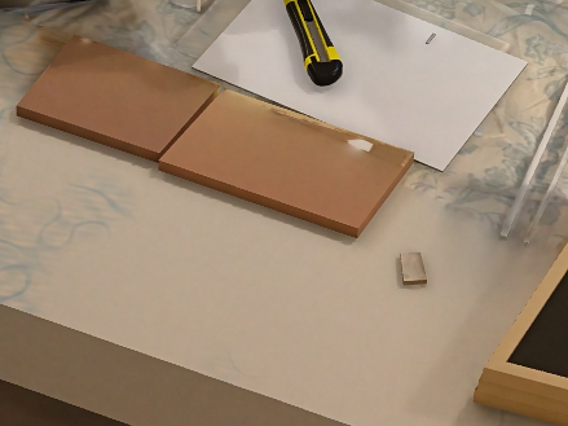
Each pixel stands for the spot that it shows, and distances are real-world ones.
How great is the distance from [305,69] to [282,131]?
0.342ft

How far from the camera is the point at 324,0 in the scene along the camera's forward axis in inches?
143.80

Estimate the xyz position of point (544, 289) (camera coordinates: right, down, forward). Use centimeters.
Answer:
(24.7, 7.3, 328.3)

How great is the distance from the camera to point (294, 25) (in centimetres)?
360.1

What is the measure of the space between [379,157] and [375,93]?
0.11m

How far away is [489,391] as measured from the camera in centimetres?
322.6

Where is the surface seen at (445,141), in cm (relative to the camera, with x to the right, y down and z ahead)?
(16.4, -7.2, 350.1)

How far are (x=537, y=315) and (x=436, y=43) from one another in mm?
453

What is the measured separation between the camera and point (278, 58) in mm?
3580

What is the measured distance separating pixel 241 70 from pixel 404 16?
0.20 meters

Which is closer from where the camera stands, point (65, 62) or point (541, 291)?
point (541, 291)

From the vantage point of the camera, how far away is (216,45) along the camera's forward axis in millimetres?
3590

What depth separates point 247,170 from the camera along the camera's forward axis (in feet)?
11.28

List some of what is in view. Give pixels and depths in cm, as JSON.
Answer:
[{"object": "reddish-brown slab", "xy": [324, 180], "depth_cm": 343.4}]

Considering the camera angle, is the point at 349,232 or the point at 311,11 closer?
the point at 349,232

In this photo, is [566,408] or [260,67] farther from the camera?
[260,67]

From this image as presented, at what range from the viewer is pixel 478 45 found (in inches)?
142.22

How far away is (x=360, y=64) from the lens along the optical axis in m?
3.58
